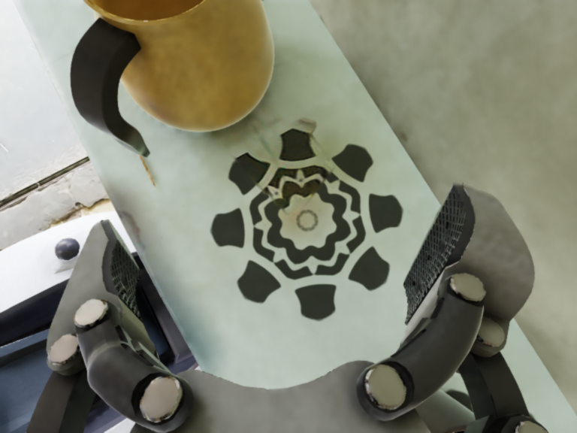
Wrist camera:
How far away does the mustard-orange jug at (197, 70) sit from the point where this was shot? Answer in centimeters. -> 19.8 cm.
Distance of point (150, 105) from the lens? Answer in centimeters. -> 23.0 cm.
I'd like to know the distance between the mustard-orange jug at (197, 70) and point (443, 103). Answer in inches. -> 6.6 in.
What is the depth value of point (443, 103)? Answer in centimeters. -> 21.0 cm.
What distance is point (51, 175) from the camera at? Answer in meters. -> 1.061 m.
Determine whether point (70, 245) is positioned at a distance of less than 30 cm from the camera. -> No.
